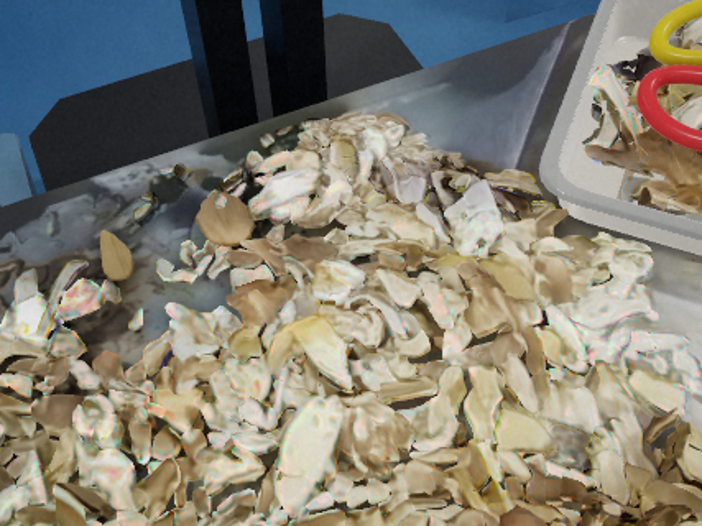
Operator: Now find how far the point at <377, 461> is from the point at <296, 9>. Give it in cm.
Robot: Looks like 69.9 centimeters.
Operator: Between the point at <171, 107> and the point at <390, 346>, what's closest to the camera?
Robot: I'd say the point at <390, 346>.
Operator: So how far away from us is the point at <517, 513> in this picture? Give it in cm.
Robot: Looks like 33.7 centimeters.
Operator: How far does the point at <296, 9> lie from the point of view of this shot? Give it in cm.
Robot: I'd say 94.2 centimeters.
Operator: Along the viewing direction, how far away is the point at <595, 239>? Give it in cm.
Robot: About 43.5 centimeters from the camera.
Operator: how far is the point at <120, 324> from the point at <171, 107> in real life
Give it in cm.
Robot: About 92.7 centimeters apart.
